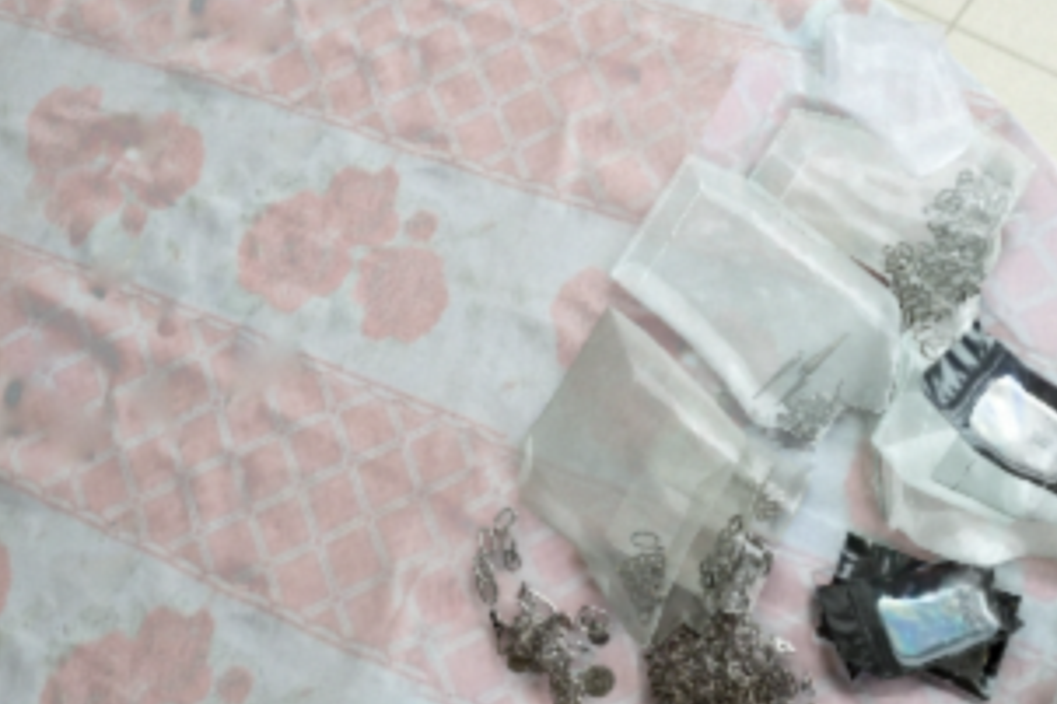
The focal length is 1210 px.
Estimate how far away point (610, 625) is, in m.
0.695
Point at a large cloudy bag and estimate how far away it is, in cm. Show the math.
Pixel: (621, 492)
Edges: (539, 419), (702, 525)
Size in the image = sqrt((702 - 539)^2 + (525 - 419)^2) = 194 px
Actual size ≈ 11.5 cm
Distance from the camera = focal length * actual size / size in the image = 1210 * 11.5 / 194 = 71.7 cm
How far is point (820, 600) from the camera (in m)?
0.670
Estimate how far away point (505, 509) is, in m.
0.727
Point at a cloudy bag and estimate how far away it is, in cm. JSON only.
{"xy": [904, 499], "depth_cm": 67.8}
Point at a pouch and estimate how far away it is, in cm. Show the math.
Pixel: (887, 646)
Edges: (833, 636), (1000, 604)
Size in the image = sqrt((1000 - 833)^2 + (636 - 604)^2) = 170 px
Actual size ≈ 9.0 cm
Distance from the camera = focal length * actual size / size in the image = 1210 * 9.0 / 170 = 64.1 cm
